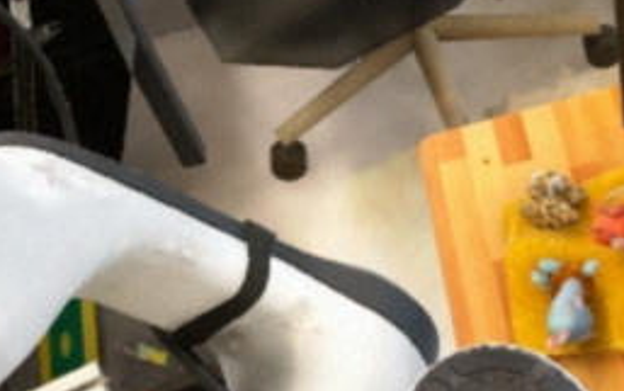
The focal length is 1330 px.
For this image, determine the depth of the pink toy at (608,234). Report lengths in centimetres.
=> 113.1 cm.
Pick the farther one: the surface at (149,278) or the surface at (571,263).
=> The surface at (571,263).
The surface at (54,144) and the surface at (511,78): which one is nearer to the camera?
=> The surface at (54,144).
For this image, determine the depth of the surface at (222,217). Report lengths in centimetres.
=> 57.9 cm.
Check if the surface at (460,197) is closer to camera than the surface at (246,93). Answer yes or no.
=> Yes.
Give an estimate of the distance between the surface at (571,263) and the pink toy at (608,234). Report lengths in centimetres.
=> 4.0 cm.
